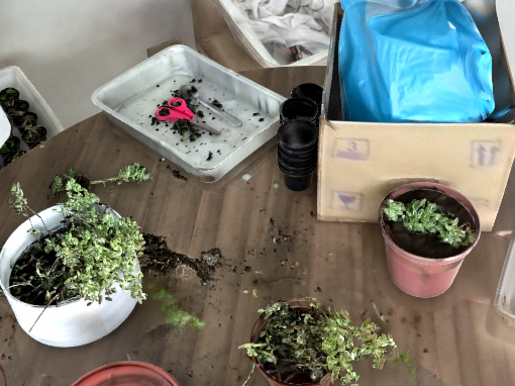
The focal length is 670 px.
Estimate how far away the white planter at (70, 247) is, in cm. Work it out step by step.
True size ≈ 20.7 cm
Opposite edges: (68, 180), (74, 346)
Size in pixels = sqrt((74 - 68)^2 + (346 - 180)^2) = 166 px
Depth = focal length * true size / size in pixels = 670 * 20.7 / 166 = 83.5 cm
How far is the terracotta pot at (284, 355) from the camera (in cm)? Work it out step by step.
True size ≈ 16.5 cm
Opposite edges: (249, 343), (395, 347)
Size in pixels = sqrt((395 - 249)^2 + (347 - 343)^2) = 146 px
Depth = focal length * true size / size in pixels = 670 * 16.5 / 146 = 75.7 cm
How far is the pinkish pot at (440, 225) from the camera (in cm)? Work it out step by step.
True size ≈ 14.5 cm
Opposite edges: (421, 182), (443, 292)
Size in pixels = sqrt((443 - 421)^2 + (292 - 182)^2) = 112 px
Depth = focal length * true size / size in pixels = 670 * 14.5 / 112 = 86.7 cm
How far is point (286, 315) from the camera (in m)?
0.80
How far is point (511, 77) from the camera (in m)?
0.90
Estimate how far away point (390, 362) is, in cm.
82.2
